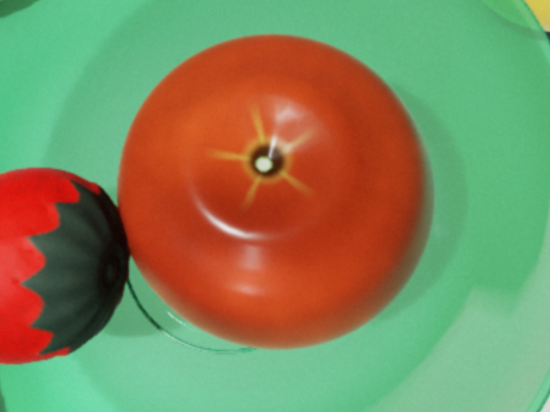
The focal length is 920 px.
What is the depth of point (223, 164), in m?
0.19
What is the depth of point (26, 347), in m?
0.19
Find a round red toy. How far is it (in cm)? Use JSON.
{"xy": [242, 156], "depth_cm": 18.9}
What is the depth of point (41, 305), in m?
0.18
